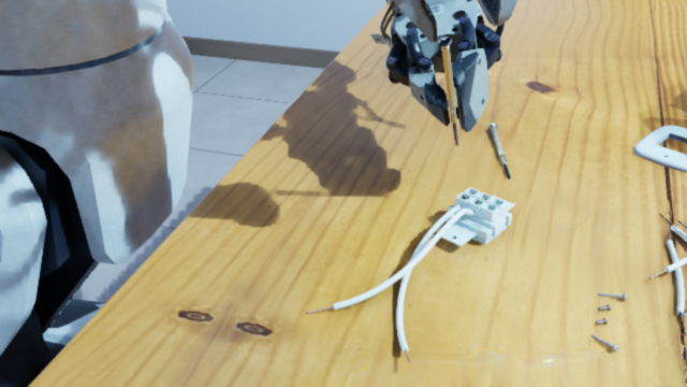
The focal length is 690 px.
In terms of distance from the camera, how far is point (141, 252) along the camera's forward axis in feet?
5.985

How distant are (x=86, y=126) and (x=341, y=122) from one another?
11.57 inches

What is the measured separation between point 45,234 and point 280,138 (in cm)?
24.1

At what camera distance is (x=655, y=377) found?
41.1cm

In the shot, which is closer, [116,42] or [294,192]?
[116,42]

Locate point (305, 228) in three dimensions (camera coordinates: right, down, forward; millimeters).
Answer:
(-31, 28, 552)

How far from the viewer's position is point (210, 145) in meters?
2.352

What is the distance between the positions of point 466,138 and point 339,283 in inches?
10.30

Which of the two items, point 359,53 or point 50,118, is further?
point 359,53

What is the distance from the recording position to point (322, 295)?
0.481 meters

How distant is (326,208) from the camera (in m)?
0.578

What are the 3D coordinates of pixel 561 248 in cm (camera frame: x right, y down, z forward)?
(16.7, 4.2, 52.5)

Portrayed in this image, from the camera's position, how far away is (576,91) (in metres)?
0.785

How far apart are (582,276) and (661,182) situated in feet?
0.568

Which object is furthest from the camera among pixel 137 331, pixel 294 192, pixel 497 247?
pixel 294 192

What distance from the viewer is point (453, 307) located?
1.534 feet

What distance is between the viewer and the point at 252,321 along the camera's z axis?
1.501ft
